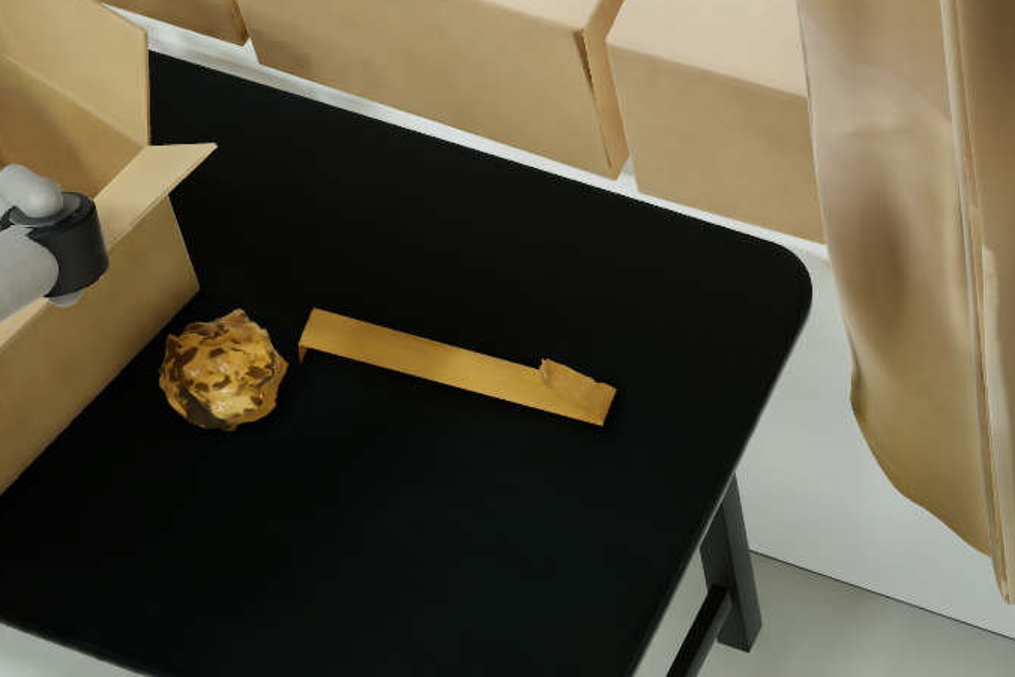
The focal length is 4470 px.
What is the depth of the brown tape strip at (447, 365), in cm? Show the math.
Physical size ~ 32.1 cm
Edges: (301, 334), (610, 401)
Apparent size = sqrt((610 - 301)**2 + (401 - 334)**2) = 316 px
Distance = focal length * physical size / apparent size = 4470 * 32.1 / 316 = 454.1 cm
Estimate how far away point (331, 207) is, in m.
4.596
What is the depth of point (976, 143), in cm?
379.5
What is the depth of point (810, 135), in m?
4.199
